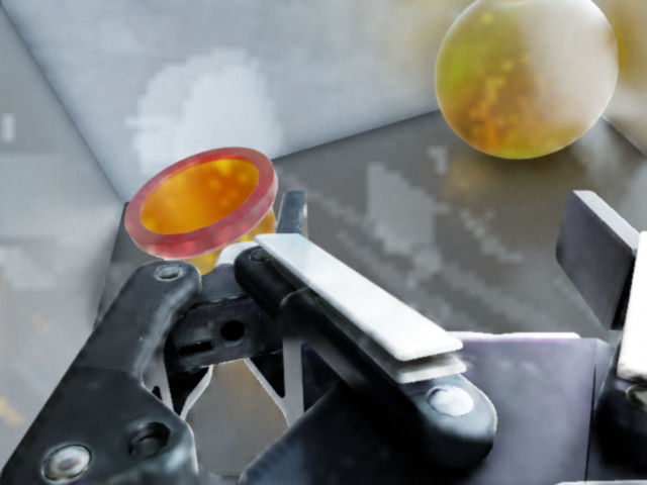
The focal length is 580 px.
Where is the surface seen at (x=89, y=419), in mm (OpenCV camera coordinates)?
(-32, 24, 79)

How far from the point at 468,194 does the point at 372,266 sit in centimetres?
5.4

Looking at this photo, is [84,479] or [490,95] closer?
[84,479]

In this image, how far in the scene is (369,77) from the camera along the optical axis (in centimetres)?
28.4

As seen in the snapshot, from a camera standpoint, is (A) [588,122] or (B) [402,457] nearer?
(B) [402,457]

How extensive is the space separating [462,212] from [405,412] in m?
0.171

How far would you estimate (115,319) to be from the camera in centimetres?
10.0

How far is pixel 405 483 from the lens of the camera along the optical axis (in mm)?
71

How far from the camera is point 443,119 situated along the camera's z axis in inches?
11.47

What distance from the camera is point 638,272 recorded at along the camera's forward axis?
100mm

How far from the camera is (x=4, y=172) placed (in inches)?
8.32

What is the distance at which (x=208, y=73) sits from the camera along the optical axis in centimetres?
27.3

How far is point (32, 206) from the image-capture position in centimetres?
22.3

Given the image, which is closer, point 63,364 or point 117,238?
point 63,364

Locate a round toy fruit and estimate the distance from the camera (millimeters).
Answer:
(506, 95), 212 millimeters

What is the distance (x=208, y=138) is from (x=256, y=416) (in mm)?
158

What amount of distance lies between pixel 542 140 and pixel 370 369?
17.2 cm

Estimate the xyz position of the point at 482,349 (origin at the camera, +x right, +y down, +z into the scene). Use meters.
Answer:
(0.026, 0.018, 0.095)
